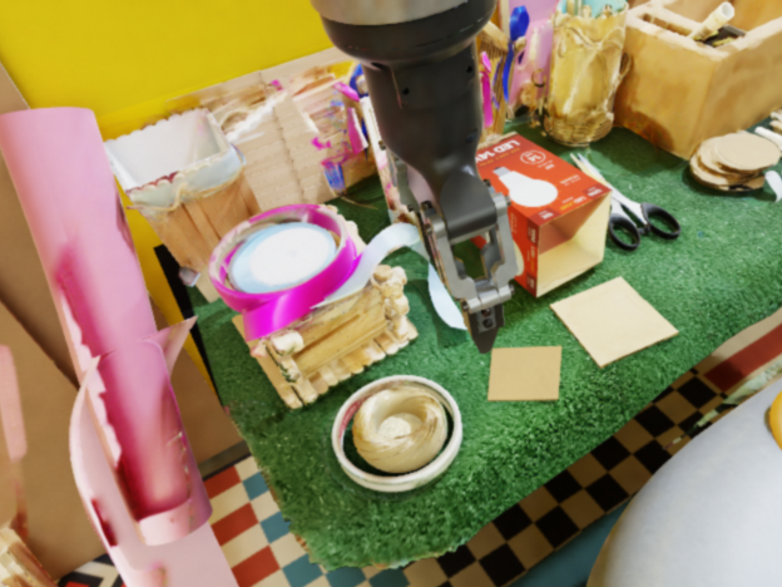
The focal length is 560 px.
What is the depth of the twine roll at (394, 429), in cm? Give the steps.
Actual span ≈ 6.4 cm
Edge pixels: (352, 429), (447, 429)
Span in pixels = 447 - 352 = 95 px
Depth = focal length × actual span / span in pixels = 560 × 6.4 / 95 = 37.7 cm
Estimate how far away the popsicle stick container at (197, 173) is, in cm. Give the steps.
Actual span ≈ 8.2 cm
Edge pixels: (150, 224), (250, 186)
Span in pixels = √((250 - 150)² + (224 - 186)²) = 107 px
Depth = focal length × actual span / span in pixels = 560 × 8.2 / 107 = 42.9 cm
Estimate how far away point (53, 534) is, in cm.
61.8
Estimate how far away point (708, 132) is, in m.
0.57
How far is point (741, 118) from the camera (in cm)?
59.3
